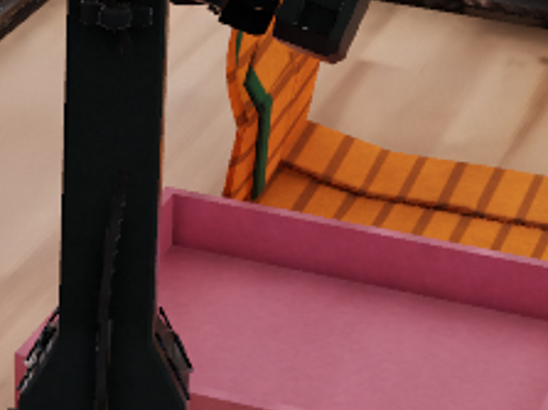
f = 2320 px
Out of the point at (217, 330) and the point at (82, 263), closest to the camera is the point at (82, 263).
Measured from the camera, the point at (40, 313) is 1.35 m away.
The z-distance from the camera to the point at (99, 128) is 0.91 m.
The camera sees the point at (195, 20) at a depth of 1.75 m.
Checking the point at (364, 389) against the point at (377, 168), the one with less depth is the point at (364, 389).
